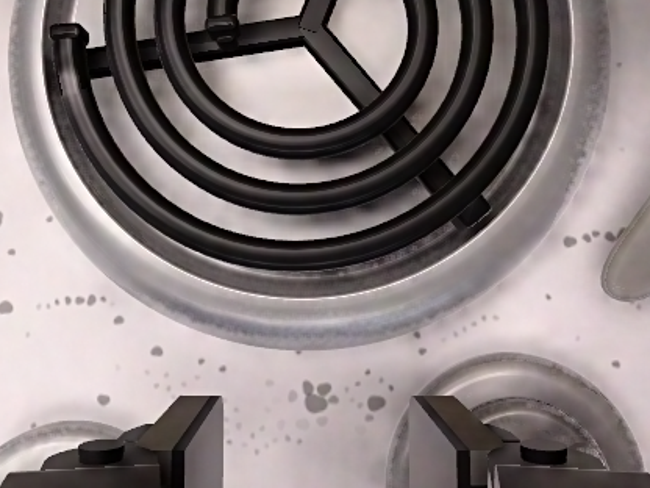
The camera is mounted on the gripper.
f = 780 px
Q1. What is the distance between the camera and the spot at (x=242, y=459)? Answer in centimetres. No need to be exact.
A1. ~17 cm

Q2. Find the real distance, not the image one, between the spot at (x=536, y=39) and the spot at (x=222, y=177). Answer in centimetres. No need to be exact.
A2. ~7 cm

Q3. distance camera the spot at (x=222, y=177)
Answer in centimetres. No need to be exact.
A3. ~16 cm

Q4. Distance of the spot at (x=446, y=169) from the lens? Answer in centimetres. No need to be exact.
A4. ~16 cm

Q5. From the camera's point of view, is the spot at (x=488, y=376) more than 7 cm away? Yes or no?
A5. yes

Q6. I need the actual distance from the spot at (x=83, y=185) to the spot at (x=242, y=459), not the on-screen one. Answer in centimetres. No need to be exact.
A6. ~7 cm

Q7. What distance separates the spot at (x=536, y=39) from the camera? Answer in centimetres. No need to be exact.
A7. ~16 cm

Q8. Give the depth of the spot at (x=296, y=10) relative to the camera. Answer in centimetres. No need to be exact.
A8. ~17 cm

